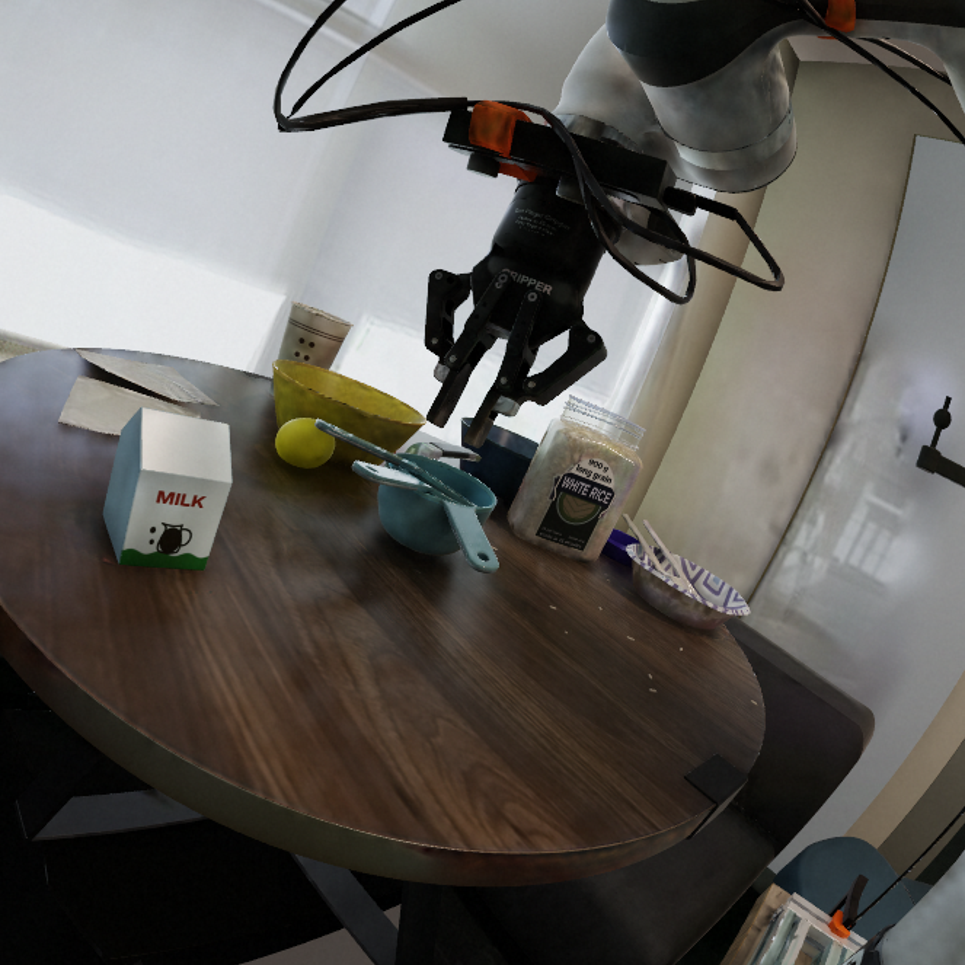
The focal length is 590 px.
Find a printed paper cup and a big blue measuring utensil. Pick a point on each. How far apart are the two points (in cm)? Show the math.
Printed paper cup: at (320, 335), depth ≈ 73.1 cm
Big blue measuring utensil: at (402, 513), depth ≈ 42.6 cm
Difference in the image plane ≈ 19.3 cm
Depth difference = 73.1 - 42.6 = 30.5 cm
Straight-line distance = √(difference in the image plane² + depth difference²) = √(19.3² + 30.5²) = 36.1 cm
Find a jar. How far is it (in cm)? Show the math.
Position in the image: (596, 438)
Opposite edges: (547, 550), (611, 412)
Size in pixels = √((611 - 547)² + (550 - 412)²) = 152 px
Physical size ≈ 15.1 cm
Distance = focal length · physical size / size in pixels = 590 · 15.1 / 152 = 58.6 cm
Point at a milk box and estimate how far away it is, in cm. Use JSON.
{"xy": [149, 514], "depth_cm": 27.2}
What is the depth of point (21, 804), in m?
0.429
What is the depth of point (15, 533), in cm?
25.0
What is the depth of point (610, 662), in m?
0.375
